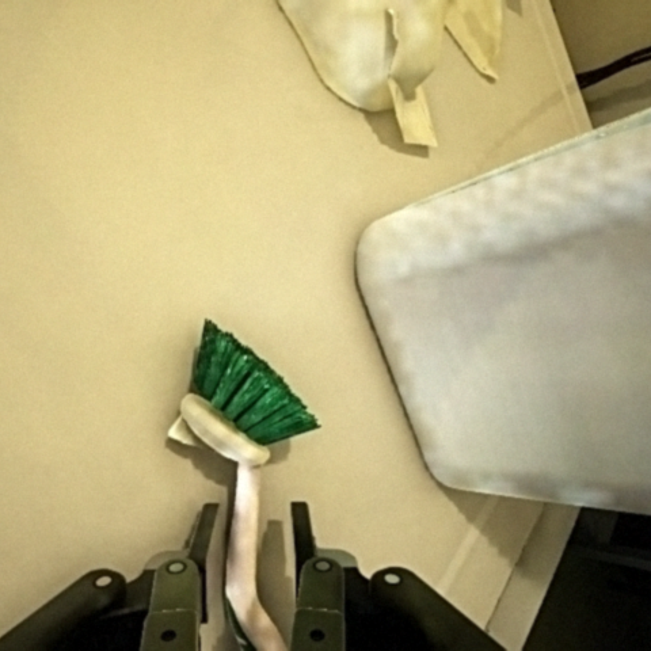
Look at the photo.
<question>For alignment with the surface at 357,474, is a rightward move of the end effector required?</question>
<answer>yes</answer>
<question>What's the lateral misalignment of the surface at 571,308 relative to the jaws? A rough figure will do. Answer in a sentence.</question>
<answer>I need to move sideways to line up with the surface at 571,308, and the move is 12 centimetres right.</answer>
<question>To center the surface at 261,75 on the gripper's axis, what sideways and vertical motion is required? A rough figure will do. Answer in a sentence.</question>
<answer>To face the surface at 261,75 head-on, the hand should translate 0 centimetres right and 19 centimetres up.</answer>
